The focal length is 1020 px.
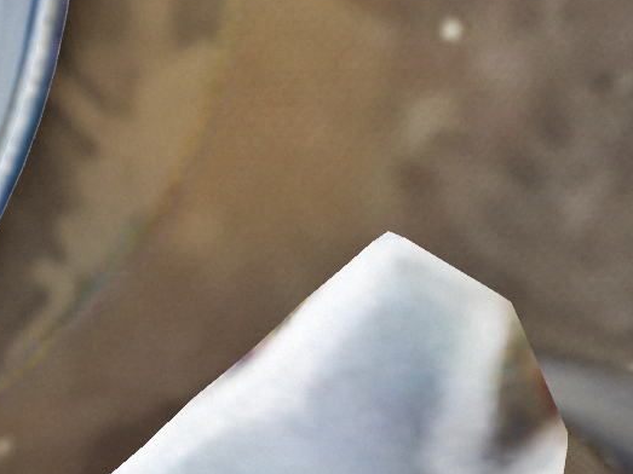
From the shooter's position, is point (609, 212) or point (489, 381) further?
point (609, 212)

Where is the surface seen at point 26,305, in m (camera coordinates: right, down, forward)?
(-0.042, 0.010, 0.150)

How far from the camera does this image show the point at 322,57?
14.3 centimetres

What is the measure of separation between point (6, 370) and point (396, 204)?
0.205ft

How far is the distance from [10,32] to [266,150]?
0.042 m

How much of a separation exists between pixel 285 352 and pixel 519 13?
0.315 ft

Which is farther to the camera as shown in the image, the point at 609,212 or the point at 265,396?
the point at 609,212

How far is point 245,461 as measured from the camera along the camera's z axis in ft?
0.218

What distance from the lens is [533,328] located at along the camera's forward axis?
0.156 m

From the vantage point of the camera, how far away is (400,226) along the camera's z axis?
151mm

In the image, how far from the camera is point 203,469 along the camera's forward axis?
6.6 cm

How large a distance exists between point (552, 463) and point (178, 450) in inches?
1.19

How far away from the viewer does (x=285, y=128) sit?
14.6 cm

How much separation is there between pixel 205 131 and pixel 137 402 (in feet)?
0.141

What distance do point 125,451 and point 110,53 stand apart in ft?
0.199

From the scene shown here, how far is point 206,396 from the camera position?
2.57 inches

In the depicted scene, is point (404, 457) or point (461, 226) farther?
point (461, 226)

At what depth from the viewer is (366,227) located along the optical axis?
0.494ft

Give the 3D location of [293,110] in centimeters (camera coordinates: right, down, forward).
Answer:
(-0.3, -1.8, 14.5)

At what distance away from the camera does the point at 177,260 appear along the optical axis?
0.150 meters

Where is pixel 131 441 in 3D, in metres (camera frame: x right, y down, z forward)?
(-0.028, 0.031, 0.158)
